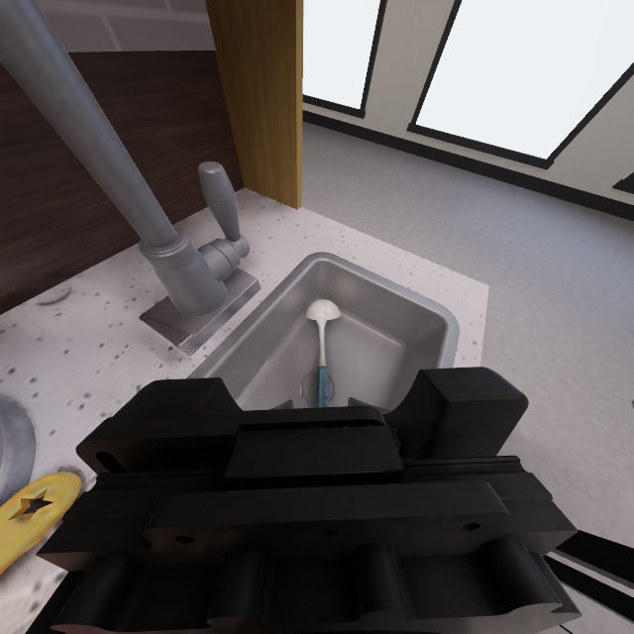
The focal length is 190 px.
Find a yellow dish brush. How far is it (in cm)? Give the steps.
Position in the image: (60, 483)
Edges: (13, 495), (46, 533)
Size in the image = sqrt((46 - 13)**2 + (533 - 495)**2) = 50 px
Actual size ~ 2.7 cm
Distance from the camera = focal length * actual size / size in the image = 190 * 2.7 / 50 = 10.3 cm
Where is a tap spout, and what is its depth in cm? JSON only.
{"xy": [46, 56], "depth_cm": 6.0}
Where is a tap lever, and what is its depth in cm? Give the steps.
Position in the image: (214, 197)
Edges: (208, 206), (235, 195)
Size in the image = sqrt((235 - 208)**2 + (206 - 195)**2) = 29 px
Actual size ~ 2.1 cm
Distance from the camera = focal length * actual size / size in the image = 190 * 2.1 / 29 = 13.8 cm
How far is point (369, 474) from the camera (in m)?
0.030
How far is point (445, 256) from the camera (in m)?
1.235
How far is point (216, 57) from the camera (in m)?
0.203
